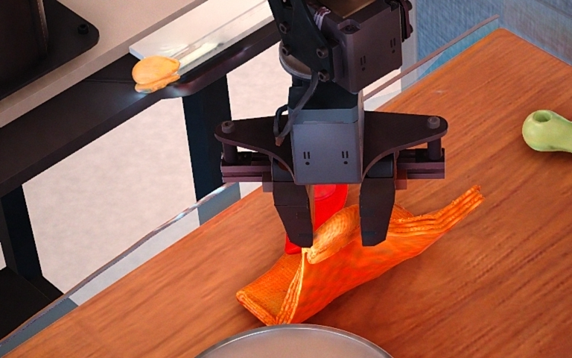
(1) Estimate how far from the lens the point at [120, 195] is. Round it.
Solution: Close to 202 cm.
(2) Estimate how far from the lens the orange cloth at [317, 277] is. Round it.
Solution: Close to 82 cm.
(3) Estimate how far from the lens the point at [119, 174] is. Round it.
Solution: Close to 205 cm.
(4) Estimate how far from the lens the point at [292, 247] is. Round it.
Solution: Close to 88 cm.
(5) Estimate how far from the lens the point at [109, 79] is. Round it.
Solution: Close to 103 cm.
